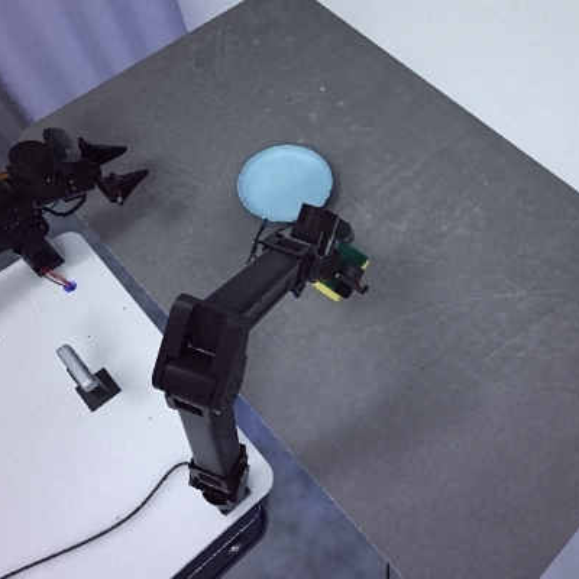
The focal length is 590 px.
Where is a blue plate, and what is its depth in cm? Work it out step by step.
Pixel: (296, 184)
Endpoints: (244, 206), (324, 159)
Span in the image = √((324 − 244)² + (206 − 159)²) = 93 px
Actual span ≈ 19.8 cm
Distance from the camera = focal length × actual span / span in the image = 590 × 19.8 / 93 = 125.6 cm
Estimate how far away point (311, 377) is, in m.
1.07
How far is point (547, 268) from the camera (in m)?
1.18
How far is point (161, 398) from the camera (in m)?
1.06
